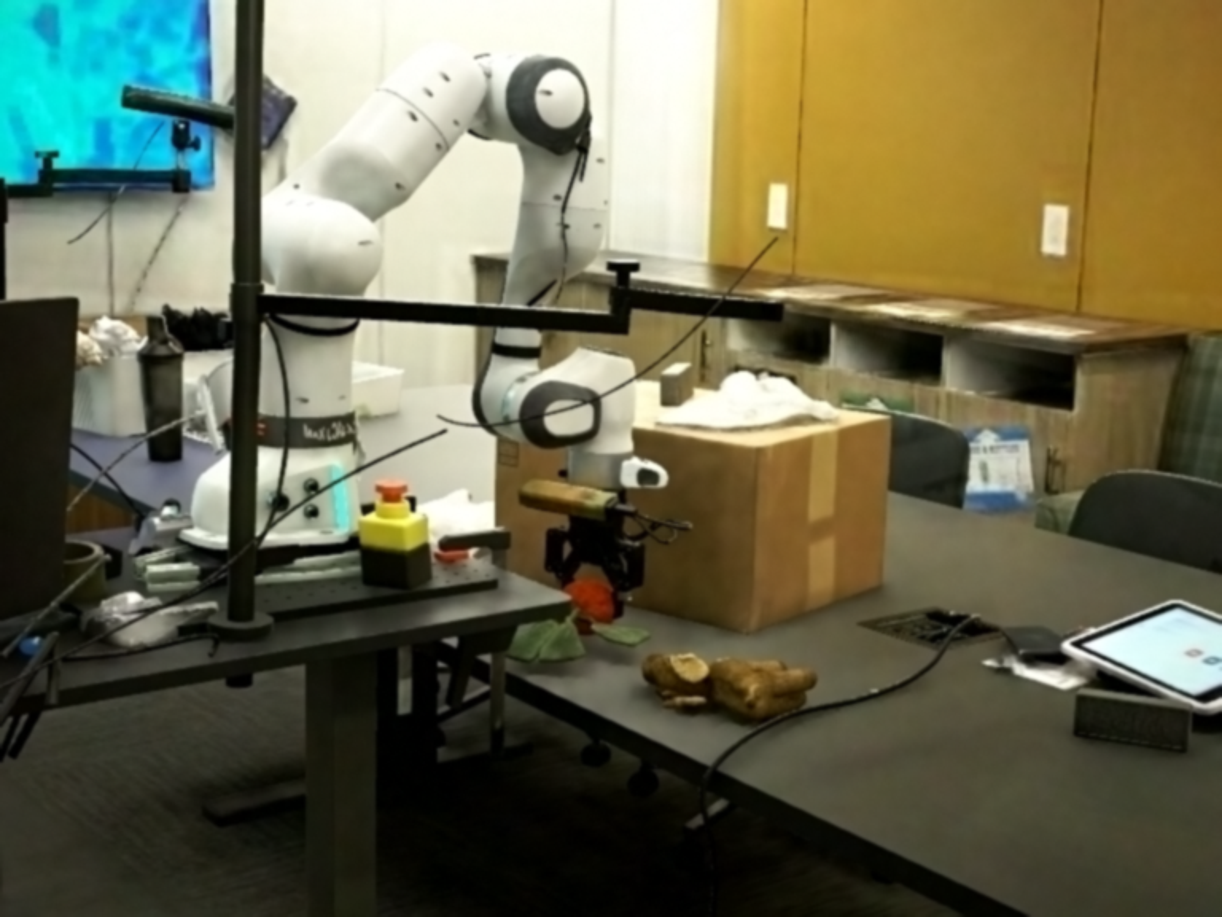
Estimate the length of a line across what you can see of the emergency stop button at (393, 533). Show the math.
Real size ≈ 12.2 cm
Edge pixels: (389, 481), (398, 588)
Apparent size = √((398 - 389)² + (588 - 481)²) = 107 px
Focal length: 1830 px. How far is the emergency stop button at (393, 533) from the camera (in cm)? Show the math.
Distance from the camera = focal length × real size / apparent size = 1830 × 12.2 / 107 = 208.7 cm
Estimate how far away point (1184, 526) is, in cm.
301.0
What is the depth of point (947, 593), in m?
2.727
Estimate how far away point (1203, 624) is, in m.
2.317
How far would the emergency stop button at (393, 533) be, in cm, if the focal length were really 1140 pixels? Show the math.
Distance from the camera = focal length × real size / apparent size = 1140 × 12.2 / 107 = 130.0 cm
